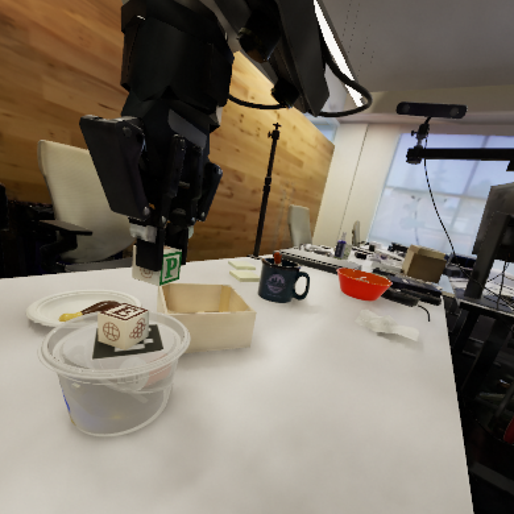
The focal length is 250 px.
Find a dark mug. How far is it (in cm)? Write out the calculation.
Pixel: (276, 284)
Endpoints: (259, 278), (309, 284)
Apparent size = sqrt((309 - 259)^2 + (284 - 278)^2) = 50 px
True size ≈ 12.6 cm
Depth = focal length * true size / apparent size = 250 * 12.6 / 50 = 63.0 cm
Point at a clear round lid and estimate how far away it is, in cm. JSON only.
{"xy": [65, 351], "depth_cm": 21.2}
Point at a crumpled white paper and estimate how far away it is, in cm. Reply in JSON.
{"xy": [377, 323], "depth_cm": 58.2}
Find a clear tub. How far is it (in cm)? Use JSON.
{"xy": [88, 409], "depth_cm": 20.8}
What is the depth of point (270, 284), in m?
0.615
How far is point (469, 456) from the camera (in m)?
1.285
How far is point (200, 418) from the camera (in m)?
0.263
